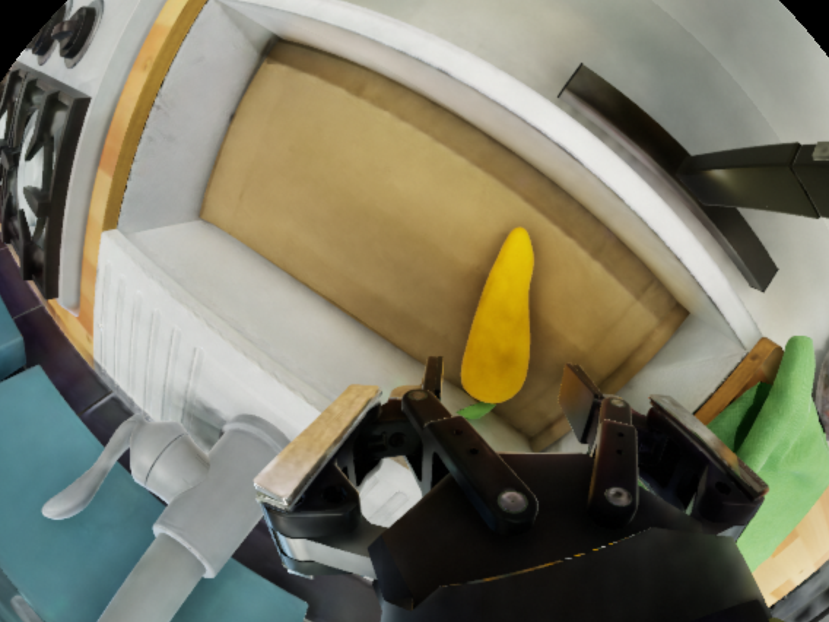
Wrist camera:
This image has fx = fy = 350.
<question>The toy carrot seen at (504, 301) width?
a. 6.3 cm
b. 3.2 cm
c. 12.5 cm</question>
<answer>b. 3.2 cm</answer>
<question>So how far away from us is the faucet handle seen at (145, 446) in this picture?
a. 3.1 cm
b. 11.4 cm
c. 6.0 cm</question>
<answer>b. 11.4 cm</answer>
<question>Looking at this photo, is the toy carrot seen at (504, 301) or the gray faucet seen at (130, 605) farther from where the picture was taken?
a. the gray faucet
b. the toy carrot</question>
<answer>b. the toy carrot</answer>
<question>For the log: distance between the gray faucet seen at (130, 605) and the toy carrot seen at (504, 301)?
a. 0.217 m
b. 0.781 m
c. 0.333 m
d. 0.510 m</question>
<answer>a. 0.217 m</answer>
